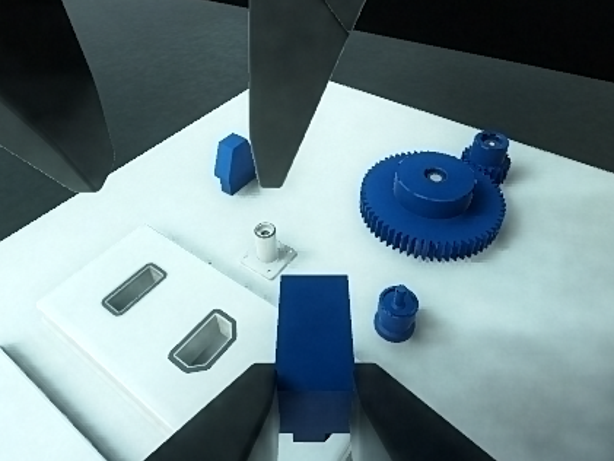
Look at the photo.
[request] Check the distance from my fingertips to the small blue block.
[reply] ~14.1 centimeters
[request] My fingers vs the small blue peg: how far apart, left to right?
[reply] right: 2.9 centimeters
